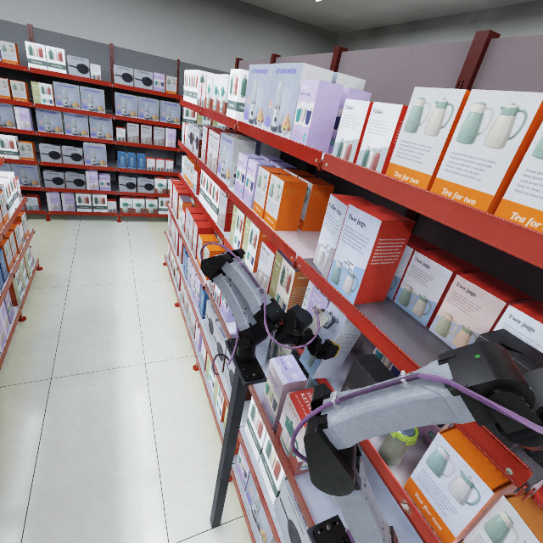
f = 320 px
**Question:** Range to the jug box @ (359, 277) (millimeters)?
**Answer:** approx. 933 mm

**Question:** Distance, pixel (515, 49) to the tall box @ (332, 212) (millimeters)?
**Answer:** approx. 746 mm

**Question:** Can you measure the jug box @ (359, 277) to pixel (377, 162) (millimeters)?
**Answer:** approx. 323 mm

**Question:** Please report the distance between the lens and pixel (81, 399). [millimeters]
**Answer:** approx. 2077 mm

**Question:** Work out how far the tall box @ (332, 212) is from the camera's viewpoint. [millimeters]
**Answer:** approx. 1057 mm

**Question:** How far from pixel (233, 104) is pixel (492, 489) (millimeters)?
**Answer:** approx. 1947 mm

**Question:** Need depth of pixel (377, 162) from the camera. [millimeters]
**Answer:** approx. 857 mm

